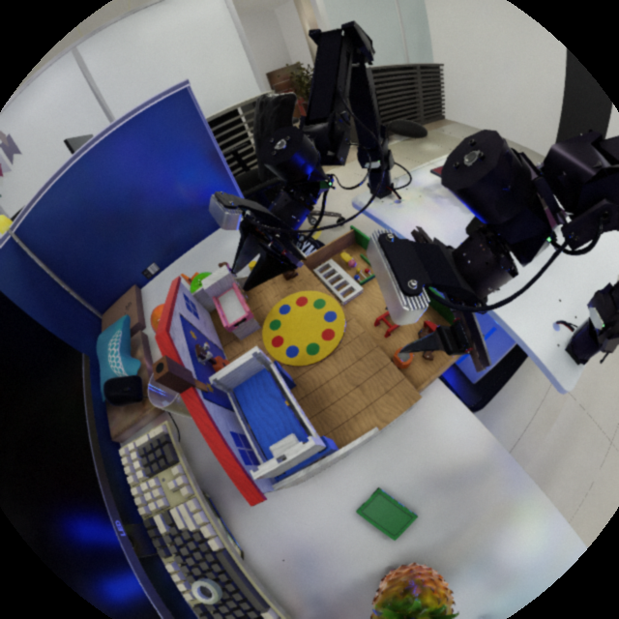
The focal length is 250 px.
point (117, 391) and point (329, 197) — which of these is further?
point (329, 197)

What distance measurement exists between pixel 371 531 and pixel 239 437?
231mm

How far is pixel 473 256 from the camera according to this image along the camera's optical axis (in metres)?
0.178

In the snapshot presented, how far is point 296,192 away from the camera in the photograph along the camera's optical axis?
308 mm

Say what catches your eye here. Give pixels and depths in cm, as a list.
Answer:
- mat (298, 340): 37.2 cm
- cot (275, 423): 23.7 cm
- crib rail (344, 277): 46.9 cm
- changing table (235, 307): 38.2 cm

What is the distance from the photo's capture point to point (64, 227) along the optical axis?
16.13 inches

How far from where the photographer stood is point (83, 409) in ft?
0.804

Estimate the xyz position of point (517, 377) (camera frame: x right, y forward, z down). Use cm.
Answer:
(98.5, 88.0, 32.2)

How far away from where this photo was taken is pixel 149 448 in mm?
332

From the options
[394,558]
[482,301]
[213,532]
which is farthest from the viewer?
[213,532]

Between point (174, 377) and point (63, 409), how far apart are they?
22.9 cm

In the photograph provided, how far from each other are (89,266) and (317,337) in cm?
67.1

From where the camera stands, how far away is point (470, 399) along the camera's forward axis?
2.598 ft

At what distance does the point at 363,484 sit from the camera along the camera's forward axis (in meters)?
0.288

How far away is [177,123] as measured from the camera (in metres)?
0.449

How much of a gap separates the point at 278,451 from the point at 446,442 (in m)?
0.242

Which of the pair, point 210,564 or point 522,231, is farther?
point 210,564

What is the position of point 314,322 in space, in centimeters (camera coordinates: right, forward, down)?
(0.8, 38.3, 2.0)
